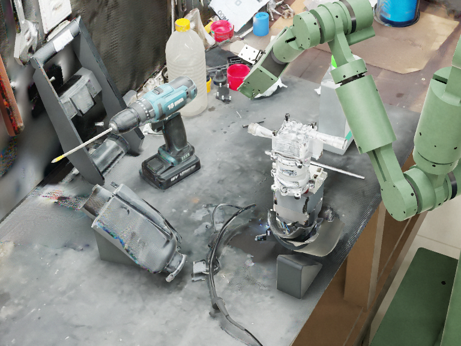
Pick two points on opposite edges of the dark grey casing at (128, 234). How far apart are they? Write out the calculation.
Physical span ≈ 19.8 cm
Edges: (86, 201), (177, 273)
Span in the image = sqrt((177 - 86)^2 + (273 - 201)^2) = 116 px
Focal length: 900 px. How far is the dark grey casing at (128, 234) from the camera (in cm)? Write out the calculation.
Depth = focal length * physical span / span in the image = 900 * 19.8 / 116 = 153.6 cm
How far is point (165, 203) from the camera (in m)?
1.738
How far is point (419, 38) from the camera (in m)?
2.167
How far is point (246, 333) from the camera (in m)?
1.509
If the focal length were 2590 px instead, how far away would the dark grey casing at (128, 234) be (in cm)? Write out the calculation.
Depth = focal length * physical span / span in the image = 2590 * 19.8 / 116 = 442.1 cm
